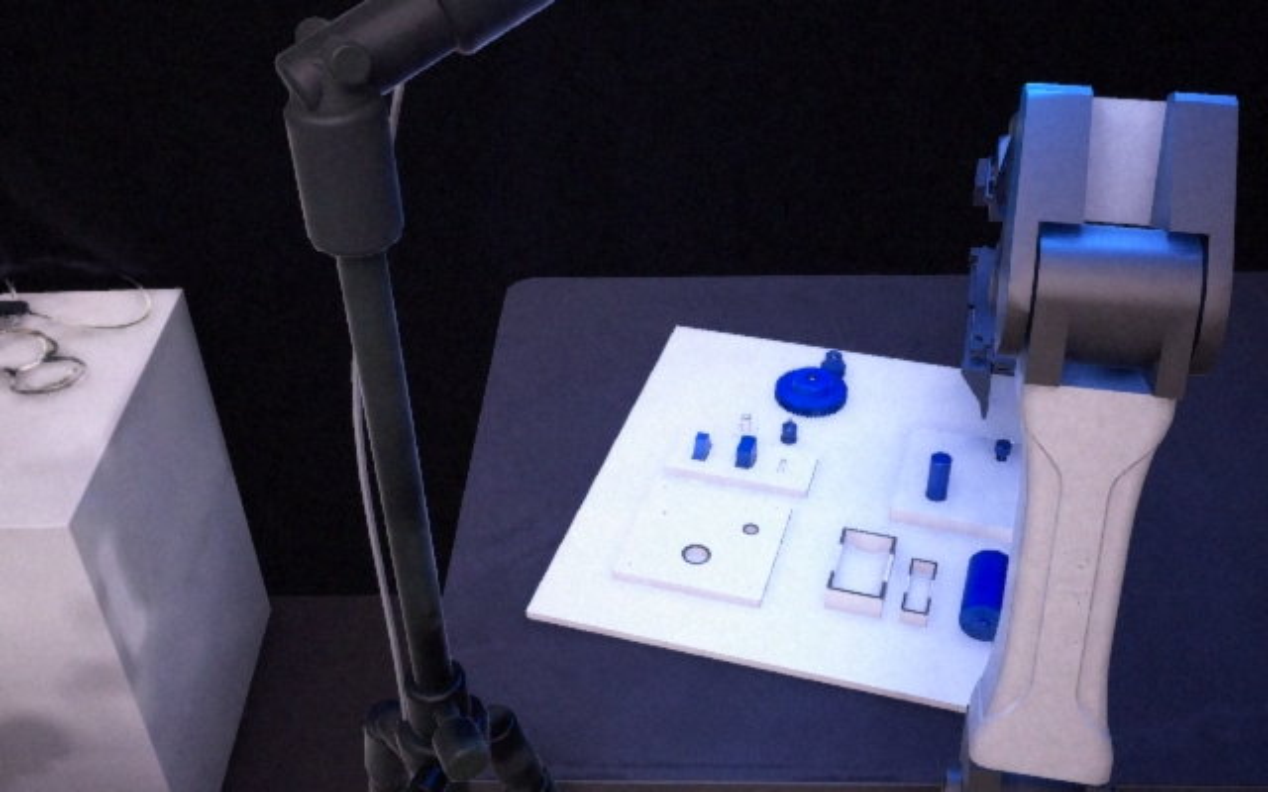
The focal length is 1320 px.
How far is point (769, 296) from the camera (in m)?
1.282
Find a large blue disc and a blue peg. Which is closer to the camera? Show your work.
Large blue disc: pixel (801, 398), depth: about 111.6 cm
Blue peg: pixel (940, 492), depth: about 99.5 cm
Depths: 99.5 < 111.6
Closer to the camera: blue peg
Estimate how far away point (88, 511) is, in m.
1.344
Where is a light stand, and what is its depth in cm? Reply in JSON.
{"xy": [353, 131], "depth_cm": 47.9}
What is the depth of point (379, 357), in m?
0.548
